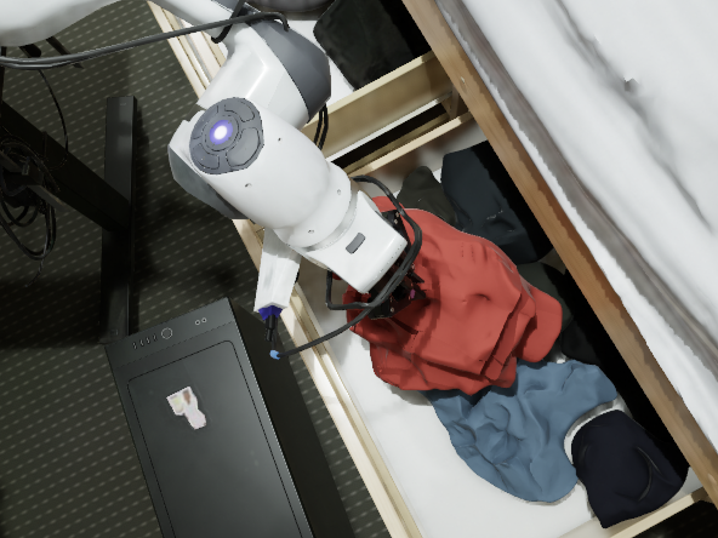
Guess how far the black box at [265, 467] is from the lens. around 1133 mm
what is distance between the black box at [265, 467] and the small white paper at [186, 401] around 174 mm
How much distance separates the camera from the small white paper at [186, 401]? around 1164 mm
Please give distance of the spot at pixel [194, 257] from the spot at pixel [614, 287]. around 1241 mm
